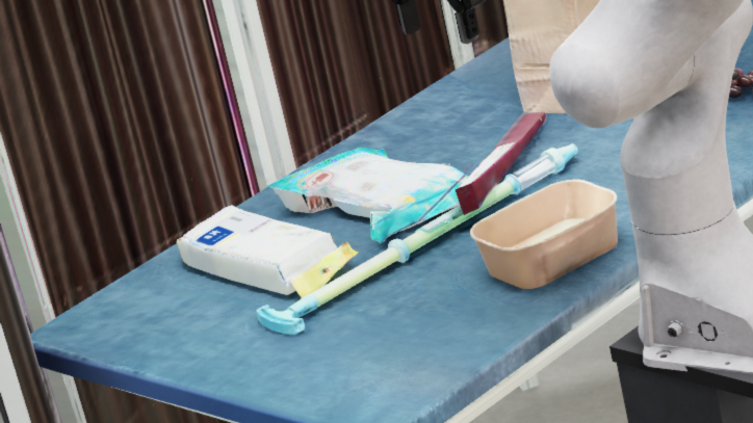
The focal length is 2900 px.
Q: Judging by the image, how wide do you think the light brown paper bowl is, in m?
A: 0.17
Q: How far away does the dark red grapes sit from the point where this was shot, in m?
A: 3.68
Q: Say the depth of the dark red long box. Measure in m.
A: 3.60
